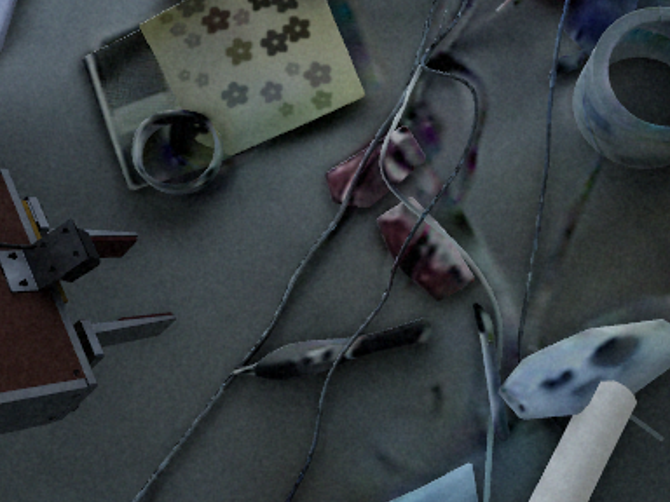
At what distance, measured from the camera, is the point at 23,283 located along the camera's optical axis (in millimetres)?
433

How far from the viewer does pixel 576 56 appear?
0.60 meters

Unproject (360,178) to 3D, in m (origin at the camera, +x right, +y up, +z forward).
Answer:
(0.018, 0.053, 0.583)

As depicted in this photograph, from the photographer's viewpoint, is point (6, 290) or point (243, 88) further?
point (243, 88)

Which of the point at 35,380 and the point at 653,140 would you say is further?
the point at 653,140

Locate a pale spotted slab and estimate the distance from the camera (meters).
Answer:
(592,377), 0.523 meters

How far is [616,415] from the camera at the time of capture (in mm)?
513

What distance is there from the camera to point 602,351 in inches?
20.74

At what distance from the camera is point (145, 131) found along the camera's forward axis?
1.942 ft

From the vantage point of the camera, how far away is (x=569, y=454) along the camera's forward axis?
0.51 m

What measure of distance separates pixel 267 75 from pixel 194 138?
0.243ft

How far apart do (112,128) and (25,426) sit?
259mm

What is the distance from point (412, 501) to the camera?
515 mm

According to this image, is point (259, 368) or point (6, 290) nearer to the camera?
point (6, 290)

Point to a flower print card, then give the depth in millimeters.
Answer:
(278, 82), 606 millimeters

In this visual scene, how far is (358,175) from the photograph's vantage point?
1.898 ft

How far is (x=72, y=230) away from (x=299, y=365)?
0.596ft

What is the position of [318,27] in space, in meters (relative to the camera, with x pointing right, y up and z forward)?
(-0.013, 0.173, 0.616)

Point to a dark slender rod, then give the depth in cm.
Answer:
(283,366), 54.3 cm
